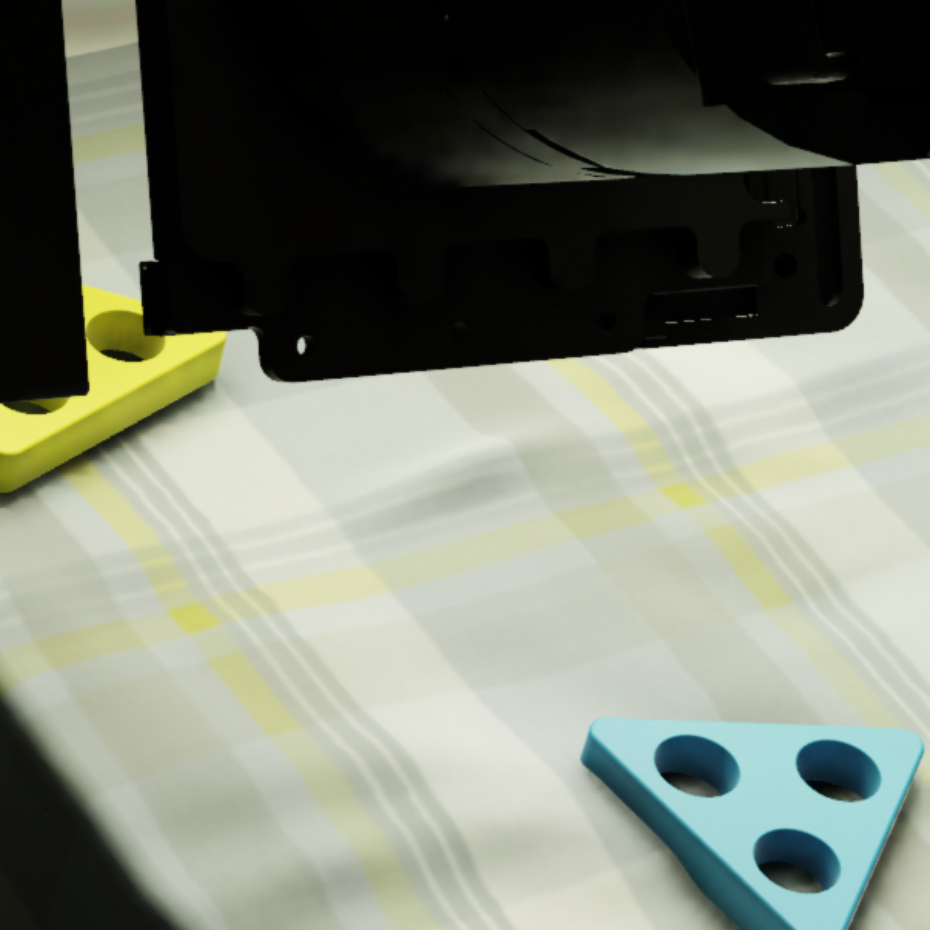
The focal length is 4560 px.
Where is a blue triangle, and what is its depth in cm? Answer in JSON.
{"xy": [749, 813], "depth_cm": 66.5}
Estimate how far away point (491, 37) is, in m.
0.48
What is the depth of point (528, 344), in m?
0.56
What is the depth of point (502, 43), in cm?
47.5
